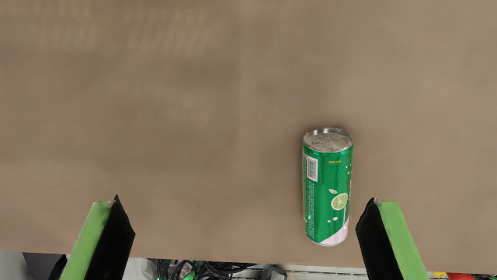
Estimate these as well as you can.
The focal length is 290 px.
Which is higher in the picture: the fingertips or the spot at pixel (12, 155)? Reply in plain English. The spot at pixel (12, 155) is higher in the picture.
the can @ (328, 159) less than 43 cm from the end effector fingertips Yes.
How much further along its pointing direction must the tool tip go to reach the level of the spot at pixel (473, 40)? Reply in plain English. The approach depth from the fingertips to the spot at pixel (473, 40) is about 20.3 cm.
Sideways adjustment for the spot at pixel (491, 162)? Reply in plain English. The left/right displacement of the spot at pixel (491, 162) relative to the tool tip is 29.3 cm right.
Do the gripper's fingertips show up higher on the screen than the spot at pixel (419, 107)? No.
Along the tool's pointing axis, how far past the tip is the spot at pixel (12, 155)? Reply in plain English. Along where the gripper points, the separation between its tips and the spot at pixel (12, 155) is 16.5 cm.
